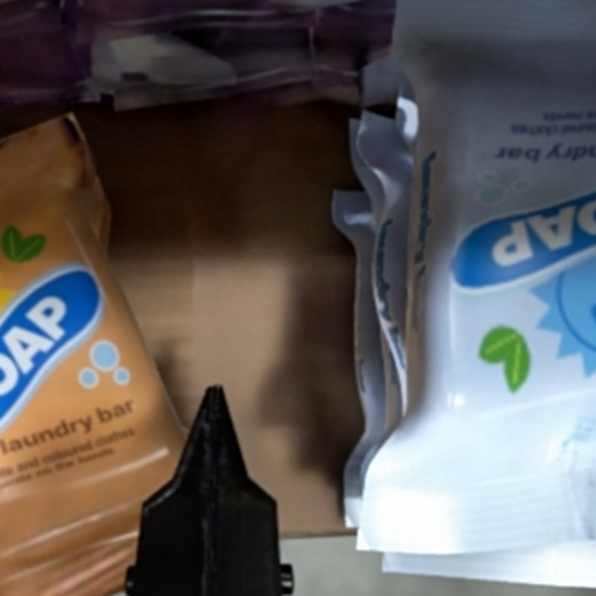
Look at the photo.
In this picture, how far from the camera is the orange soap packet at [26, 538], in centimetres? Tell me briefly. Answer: From the lens, the orange soap packet at [26, 538] is about 16.4 centimetres away.
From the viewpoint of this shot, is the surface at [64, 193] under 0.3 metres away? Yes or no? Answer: Yes
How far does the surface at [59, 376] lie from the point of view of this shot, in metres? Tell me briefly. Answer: The surface at [59, 376] sits 0.173 metres from the camera.
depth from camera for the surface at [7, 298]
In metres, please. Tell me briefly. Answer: The surface at [7, 298] sits 0.176 metres from the camera.
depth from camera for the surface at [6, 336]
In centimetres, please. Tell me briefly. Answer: The z-distance from the camera to the surface at [6, 336] is 17.3 centimetres.
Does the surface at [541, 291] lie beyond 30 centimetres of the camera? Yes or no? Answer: No
